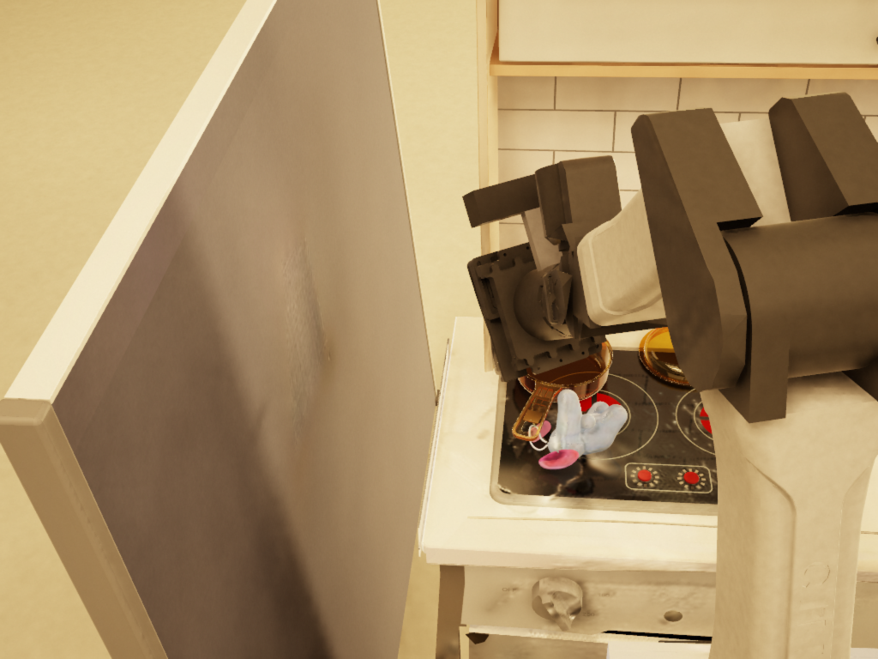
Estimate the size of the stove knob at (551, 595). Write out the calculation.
True span ~ 4.1 cm
Opposite edges: (534, 584), (579, 613)
Span in the image = sqrt((579 - 534)**2 + (613 - 584)**2) = 54 px
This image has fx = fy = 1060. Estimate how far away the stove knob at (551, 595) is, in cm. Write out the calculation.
Distance from the camera = focal length * true span / span in the image = 1060 * 4.1 / 54 = 80.5 cm
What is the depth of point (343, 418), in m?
1.212
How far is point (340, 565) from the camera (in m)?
1.186
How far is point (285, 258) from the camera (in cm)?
99.8
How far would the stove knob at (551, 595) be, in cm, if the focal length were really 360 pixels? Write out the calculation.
Distance from the camera = focal length * true span / span in the image = 360 * 4.1 / 54 = 27.3 cm
